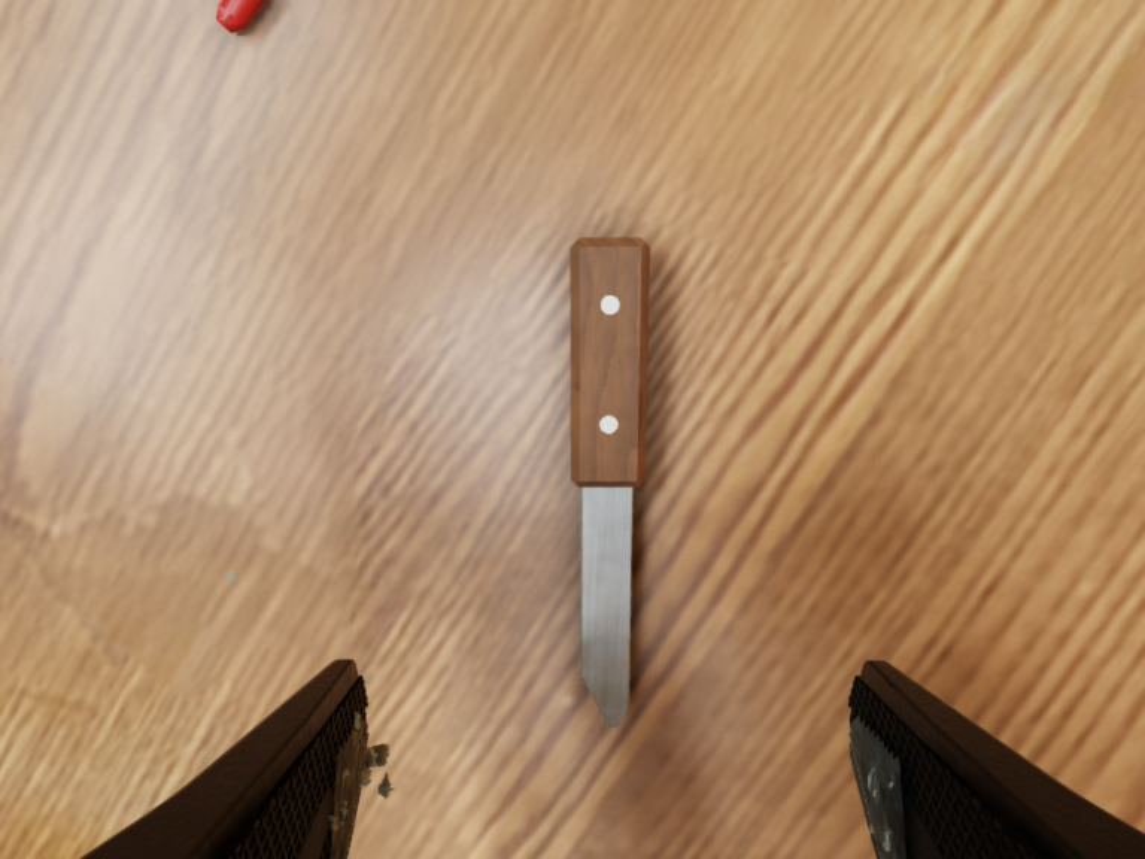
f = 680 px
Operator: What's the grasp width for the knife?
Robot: 0.015 m
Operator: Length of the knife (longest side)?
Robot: 0.117 m
